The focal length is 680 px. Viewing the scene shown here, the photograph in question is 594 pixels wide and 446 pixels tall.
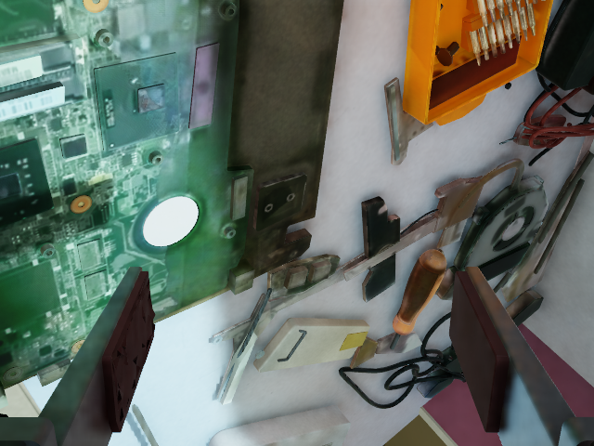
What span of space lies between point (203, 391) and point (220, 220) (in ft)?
0.544

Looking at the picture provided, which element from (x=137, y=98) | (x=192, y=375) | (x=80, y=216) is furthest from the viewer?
(x=192, y=375)

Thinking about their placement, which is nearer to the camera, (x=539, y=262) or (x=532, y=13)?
(x=532, y=13)

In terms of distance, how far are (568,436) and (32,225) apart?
0.220 m

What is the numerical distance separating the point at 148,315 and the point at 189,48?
12.1cm

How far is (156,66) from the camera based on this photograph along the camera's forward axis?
0.260m

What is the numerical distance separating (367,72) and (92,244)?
6.46 inches

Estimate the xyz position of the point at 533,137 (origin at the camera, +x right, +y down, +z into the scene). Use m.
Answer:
(0.168, -0.061, 0.485)

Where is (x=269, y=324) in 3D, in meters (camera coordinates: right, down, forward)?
(-0.018, 0.068, 0.455)

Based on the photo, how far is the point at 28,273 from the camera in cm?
28.7

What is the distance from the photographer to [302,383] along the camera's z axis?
54.0cm

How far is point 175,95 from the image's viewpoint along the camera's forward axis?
0.274 metres

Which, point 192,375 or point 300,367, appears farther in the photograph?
point 300,367

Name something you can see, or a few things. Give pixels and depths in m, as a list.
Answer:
- laptop cooling fan (514, 215): 0.551 m
- flat triangular bracket (399, 131): 0.400 m
- orange handled screwdriver (431, 267): 0.507 m
- beige rectangular block (279, 354): 0.468 m
- black rounded case (592, 28): 0.413 m

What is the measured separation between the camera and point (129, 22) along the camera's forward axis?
0.243 meters

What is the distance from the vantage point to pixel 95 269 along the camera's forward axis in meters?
0.309

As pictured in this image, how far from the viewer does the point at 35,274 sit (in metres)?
0.290

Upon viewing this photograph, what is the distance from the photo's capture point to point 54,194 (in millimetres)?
270
